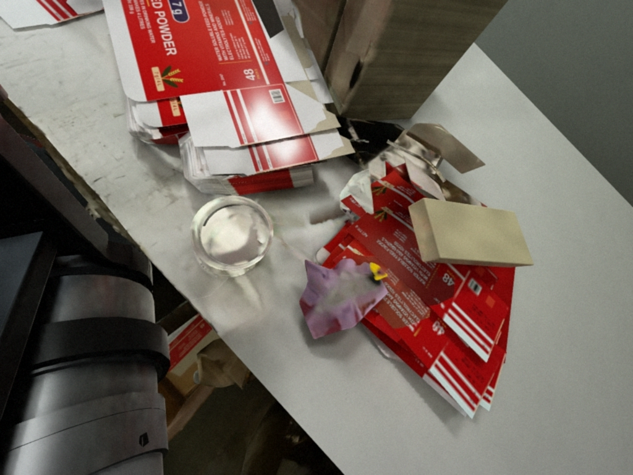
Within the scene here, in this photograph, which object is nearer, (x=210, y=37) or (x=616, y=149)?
(x=210, y=37)

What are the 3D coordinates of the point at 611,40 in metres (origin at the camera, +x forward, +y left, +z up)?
(0.769, -1.110, 0.740)

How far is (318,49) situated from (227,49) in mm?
172

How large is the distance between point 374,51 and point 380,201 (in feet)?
0.723

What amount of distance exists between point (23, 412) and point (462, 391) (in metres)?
0.416

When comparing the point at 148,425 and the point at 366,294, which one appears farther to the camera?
the point at 366,294

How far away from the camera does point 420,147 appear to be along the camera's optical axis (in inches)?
16.23

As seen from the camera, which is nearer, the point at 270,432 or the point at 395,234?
the point at 395,234

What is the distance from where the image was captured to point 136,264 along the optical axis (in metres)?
0.119

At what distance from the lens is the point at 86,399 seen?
6.8 centimetres

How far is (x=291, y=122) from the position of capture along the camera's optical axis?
293 millimetres

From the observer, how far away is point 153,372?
0.094 metres

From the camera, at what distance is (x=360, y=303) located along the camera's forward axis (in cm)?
27.4

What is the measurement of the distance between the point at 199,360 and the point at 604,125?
176.0cm

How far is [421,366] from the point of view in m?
0.320

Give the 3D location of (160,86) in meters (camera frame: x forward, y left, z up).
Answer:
(0.272, 0.208, 0.200)

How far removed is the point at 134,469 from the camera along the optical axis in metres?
0.066
